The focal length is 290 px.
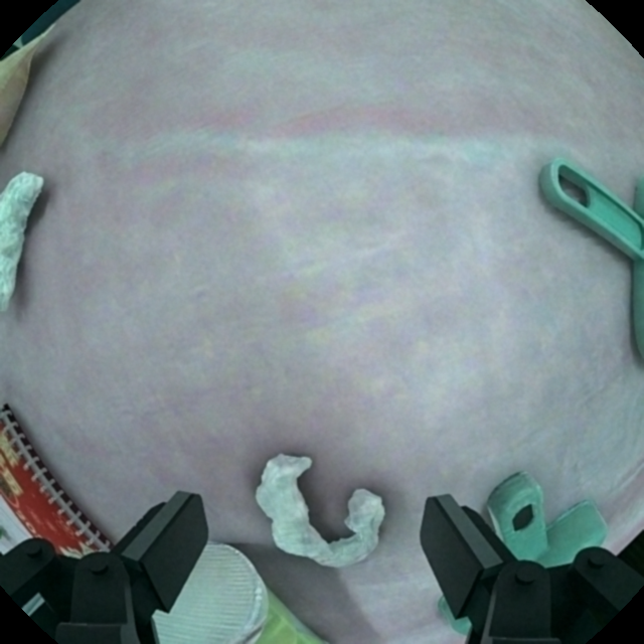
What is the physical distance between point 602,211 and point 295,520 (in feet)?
0.607

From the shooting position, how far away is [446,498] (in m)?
0.070

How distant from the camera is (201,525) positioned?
7.1cm

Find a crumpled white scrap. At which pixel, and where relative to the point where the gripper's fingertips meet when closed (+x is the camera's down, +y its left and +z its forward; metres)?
[287, 469], offset (-0.012, 0.009, 0.016)

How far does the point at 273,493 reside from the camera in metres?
0.091

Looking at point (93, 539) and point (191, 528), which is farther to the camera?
point (93, 539)

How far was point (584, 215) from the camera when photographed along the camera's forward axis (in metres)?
0.078

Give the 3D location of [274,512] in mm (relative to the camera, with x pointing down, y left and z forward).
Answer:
(74, 18, 93)

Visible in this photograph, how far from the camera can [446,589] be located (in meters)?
0.048

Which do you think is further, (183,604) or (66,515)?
(66,515)

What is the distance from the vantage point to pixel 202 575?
87 mm

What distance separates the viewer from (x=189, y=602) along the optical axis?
0.229 feet

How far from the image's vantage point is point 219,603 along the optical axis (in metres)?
0.071

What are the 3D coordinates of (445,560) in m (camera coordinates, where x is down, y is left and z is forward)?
(0.065, -0.033, 0.054)

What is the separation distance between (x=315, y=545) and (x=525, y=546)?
0.396 feet

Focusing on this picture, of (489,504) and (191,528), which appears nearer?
(191,528)

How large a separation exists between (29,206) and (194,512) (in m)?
0.158

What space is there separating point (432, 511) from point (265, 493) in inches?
2.35
